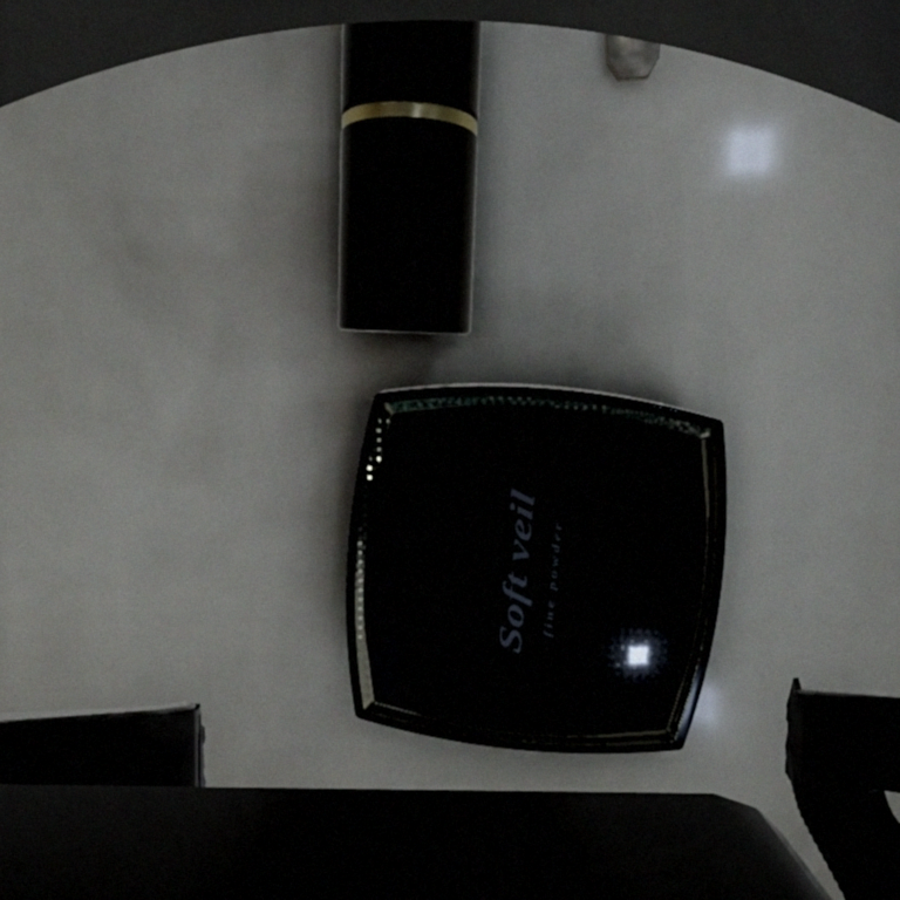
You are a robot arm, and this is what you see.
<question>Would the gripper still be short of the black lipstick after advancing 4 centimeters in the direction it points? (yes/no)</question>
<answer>no</answer>
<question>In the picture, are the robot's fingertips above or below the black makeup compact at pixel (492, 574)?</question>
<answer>below</answer>
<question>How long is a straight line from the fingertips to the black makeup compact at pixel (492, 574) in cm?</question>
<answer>approx. 3.6 centimeters</answer>
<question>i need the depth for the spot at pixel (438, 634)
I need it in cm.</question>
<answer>approx. 14.1 centimeters</answer>
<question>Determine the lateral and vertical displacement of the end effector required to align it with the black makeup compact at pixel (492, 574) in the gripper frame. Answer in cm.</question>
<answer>0.1 centimeters right, 1.5 centimeters up</answer>
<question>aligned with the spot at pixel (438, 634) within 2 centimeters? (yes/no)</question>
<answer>yes</answer>
